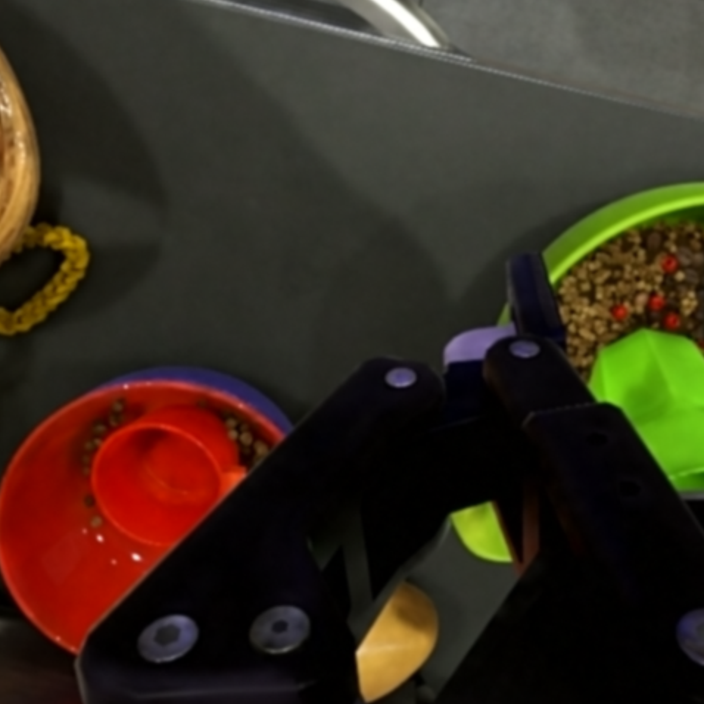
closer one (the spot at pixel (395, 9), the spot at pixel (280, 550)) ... The spot at pixel (280, 550).
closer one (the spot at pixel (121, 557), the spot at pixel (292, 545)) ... The spot at pixel (292, 545).
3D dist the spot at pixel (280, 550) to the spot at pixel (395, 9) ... 39.8 cm.
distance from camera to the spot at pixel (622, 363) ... 37.1 cm.
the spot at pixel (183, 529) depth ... 41.8 cm.
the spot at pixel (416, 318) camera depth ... 41.9 cm.
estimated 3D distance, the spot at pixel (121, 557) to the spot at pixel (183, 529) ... 5.3 cm.
